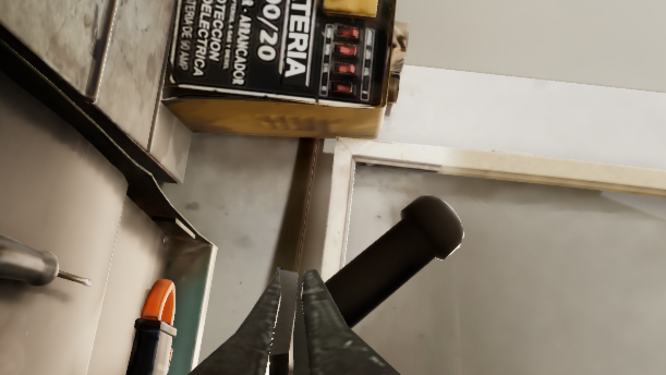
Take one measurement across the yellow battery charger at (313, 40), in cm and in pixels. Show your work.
Physical size: about 26.8 cm
Opposite edges: (174, 20), (392, 52)
Size in the image = sqrt((392 - 174)^2 + (52 - 20)^2) = 220 px
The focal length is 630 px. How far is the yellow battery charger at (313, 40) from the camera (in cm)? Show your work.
Depth = focal length * physical size / size in the image = 630 * 26.8 / 220 = 76.7 cm
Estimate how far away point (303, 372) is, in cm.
8.6
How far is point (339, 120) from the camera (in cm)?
81.7
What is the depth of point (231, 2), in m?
0.774
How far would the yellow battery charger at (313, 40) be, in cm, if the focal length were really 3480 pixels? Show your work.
Depth = focal length * physical size / size in the image = 3480 * 26.8 / 220 = 423.9 cm
